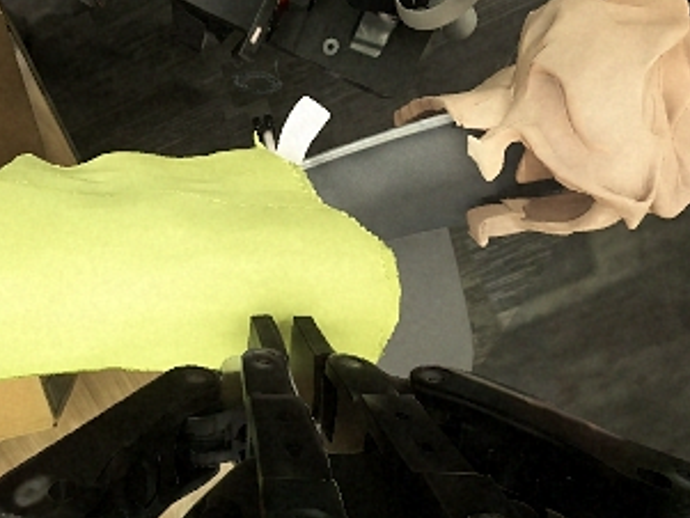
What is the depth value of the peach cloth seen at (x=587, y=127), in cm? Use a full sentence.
The camera's distance to the peach cloth seen at (x=587, y=127) comes out to 35.7 centimeters.
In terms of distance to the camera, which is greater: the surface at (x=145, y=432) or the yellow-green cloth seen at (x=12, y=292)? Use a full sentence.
Comparing the surface at (x=145, y=432) with the yellow-green cloth seen at (x=12, y=292), the object at greater depth is the yellow-green cloth seen at (x=12, y=292).
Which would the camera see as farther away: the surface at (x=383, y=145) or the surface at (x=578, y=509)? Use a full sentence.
Between the surface at (x=578, y=509) and the surface at (x=383, y=145), the one that lies farther from the camera is the surface at (x=383, y=145).
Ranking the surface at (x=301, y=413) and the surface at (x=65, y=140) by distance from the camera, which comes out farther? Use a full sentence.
In this photo, of the surface at (x=301, y=413) and the surface at (x=65, y=140), the more distant one is the surface at (x=65, y=140).
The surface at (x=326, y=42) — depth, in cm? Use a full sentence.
The range from the camera to the surface at (x=326, y=42) is 59.9 centimeters.
